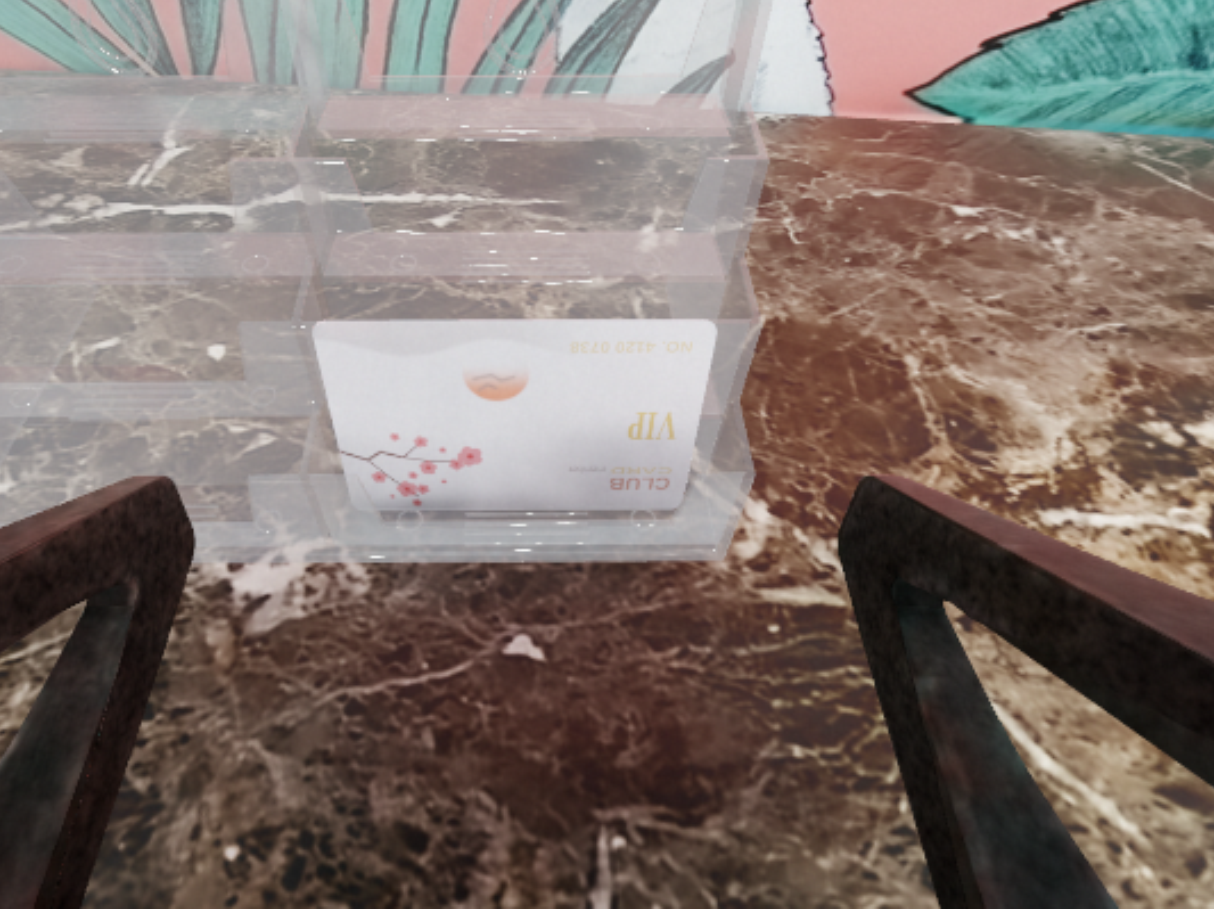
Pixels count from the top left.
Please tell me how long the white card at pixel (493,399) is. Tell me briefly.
The estimated length of the white card at pixel (493,399) is 86 mm.
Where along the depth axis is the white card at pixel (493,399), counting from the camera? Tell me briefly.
The distance between the lens and the white card at pixel (493,399) is 145 mm.
